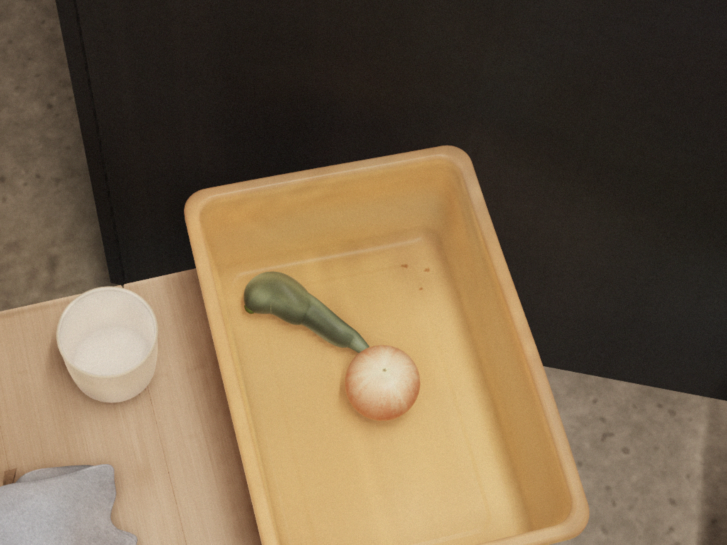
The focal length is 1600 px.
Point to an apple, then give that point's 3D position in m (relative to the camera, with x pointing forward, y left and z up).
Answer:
[386, 378], at (1.507, -0.022, -0.100)

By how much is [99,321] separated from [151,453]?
14.3 centimetres

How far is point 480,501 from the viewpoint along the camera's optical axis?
60.02 inches

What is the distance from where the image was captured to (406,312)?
1.611m

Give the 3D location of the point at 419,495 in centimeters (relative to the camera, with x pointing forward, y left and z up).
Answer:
(152.4, -5.4, -21.3)

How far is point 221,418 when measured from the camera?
155.3 centimetres

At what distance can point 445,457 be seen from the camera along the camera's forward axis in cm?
154.3

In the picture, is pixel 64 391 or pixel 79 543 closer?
pixel 79 543

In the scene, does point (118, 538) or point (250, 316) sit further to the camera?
point (250, 316)

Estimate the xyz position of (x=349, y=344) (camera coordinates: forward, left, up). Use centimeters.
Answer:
(157.5, 1.4, -7.1)

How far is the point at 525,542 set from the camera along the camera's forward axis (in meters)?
1.375

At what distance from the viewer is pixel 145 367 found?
1.507 metres

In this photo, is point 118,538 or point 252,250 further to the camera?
point 252,250

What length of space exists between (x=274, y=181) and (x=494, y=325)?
0.825 feet

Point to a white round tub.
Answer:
(93,334)

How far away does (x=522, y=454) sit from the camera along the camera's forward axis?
1.504 m

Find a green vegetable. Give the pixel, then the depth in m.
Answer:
[280,288], 1.570 m

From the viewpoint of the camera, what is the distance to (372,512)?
1.514 meters

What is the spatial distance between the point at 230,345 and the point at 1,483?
0.264m

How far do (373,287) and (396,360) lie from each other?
0.420 ft
